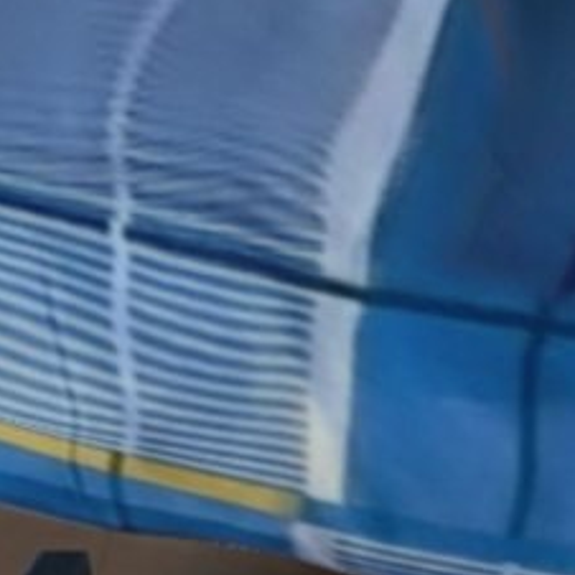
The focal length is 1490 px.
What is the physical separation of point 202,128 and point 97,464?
72 millimetres

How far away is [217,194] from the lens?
11.32 inches

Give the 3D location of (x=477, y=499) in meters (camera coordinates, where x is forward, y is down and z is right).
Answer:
(0.276, 0.040, 0.035)

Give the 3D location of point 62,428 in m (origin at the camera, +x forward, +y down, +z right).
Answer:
(0.298, 0.028, -0.044)

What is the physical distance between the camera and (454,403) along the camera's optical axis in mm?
270

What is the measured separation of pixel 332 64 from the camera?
0.945 feet

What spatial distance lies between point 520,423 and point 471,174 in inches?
1.85

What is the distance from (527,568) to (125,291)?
94 mm

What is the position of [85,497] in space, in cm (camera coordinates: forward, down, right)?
(31.6, 4.4, -4.2)

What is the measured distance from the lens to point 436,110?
0.912 feet

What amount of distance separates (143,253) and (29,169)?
0.096ft

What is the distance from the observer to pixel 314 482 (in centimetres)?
28.8

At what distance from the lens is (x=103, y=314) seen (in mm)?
292

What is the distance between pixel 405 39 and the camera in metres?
0.284

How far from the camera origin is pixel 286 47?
0.292m

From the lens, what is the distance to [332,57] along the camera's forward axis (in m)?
0.288
